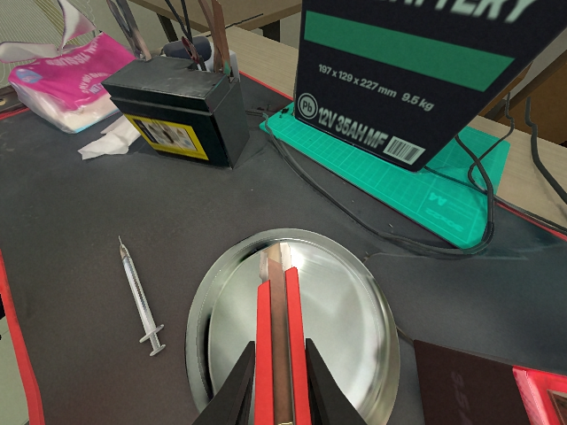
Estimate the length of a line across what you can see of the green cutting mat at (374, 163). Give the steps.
Physical span ≈ 29.8 cm
Opposite edges: (283, 108), (484, 229)
Apparent span = sqrt((484 - 283)^2 + (229 - 108)^2) = 235 px
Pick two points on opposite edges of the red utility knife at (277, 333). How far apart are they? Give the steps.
Physical span ≈ 2.8 cm
Opposite edges: (256, 333), (303, 333)
Apparent span = 303 - 256 = 47 px
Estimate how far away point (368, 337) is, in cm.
13.4
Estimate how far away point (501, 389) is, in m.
0.077
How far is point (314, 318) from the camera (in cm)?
14.0
